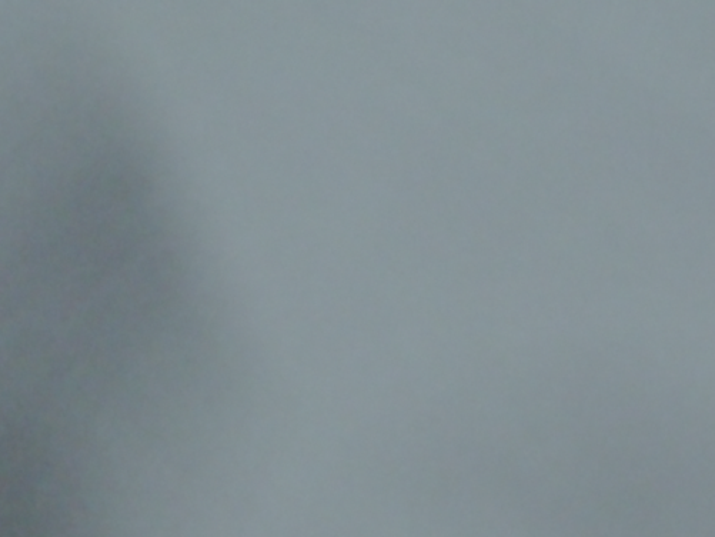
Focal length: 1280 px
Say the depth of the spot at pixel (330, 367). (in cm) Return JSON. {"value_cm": 15.8}
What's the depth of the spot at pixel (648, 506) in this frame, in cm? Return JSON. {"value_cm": 15.9}
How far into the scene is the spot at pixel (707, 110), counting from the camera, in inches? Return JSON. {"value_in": 7.0}
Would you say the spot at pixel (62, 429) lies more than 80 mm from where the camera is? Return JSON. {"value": true}
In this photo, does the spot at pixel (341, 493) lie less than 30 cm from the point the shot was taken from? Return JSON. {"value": true}
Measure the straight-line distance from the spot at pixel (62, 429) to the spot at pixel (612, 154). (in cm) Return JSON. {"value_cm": 8.0}
